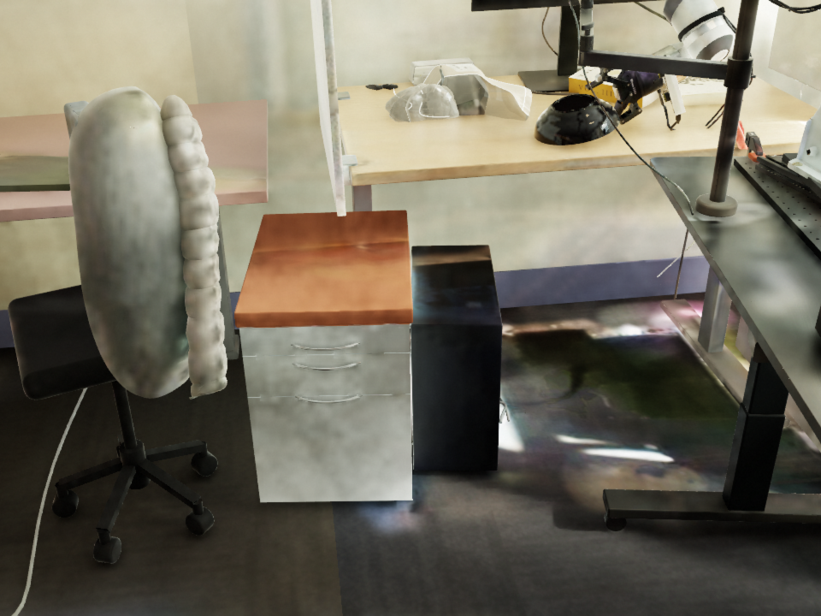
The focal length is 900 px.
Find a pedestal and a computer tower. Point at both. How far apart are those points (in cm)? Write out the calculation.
Pedestal: at (354, 391), depth: about 206.4 cm
Computer tower: at (455, 293), depth: about 225.5 cm
Offset across the image: about 34.3 cm
Depth offset = 225.5 - 206.4 = 19.1 cm
Straight-line distance = sqrt(offset across the image^2 + depth offset^2) = sqrt(34.3^2 + 19.1^2) = 39.3 cm
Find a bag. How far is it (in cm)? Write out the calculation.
Position in the image: (403, 109)
Opposite edges: (390, 117), (448, 92)
Size in the image = sqrt((448 - 390)^2 + (117 - 92)^2) = 63 px
True size: about 16.1 cm
Depth = focal length * true size / size in the image = 900 * 16.1 / 63 = 230.0 cm
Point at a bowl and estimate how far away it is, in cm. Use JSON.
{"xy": [585, 110], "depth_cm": 204.7}
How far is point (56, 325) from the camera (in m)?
1.99
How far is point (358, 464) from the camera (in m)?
2.17
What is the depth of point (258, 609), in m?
1.97
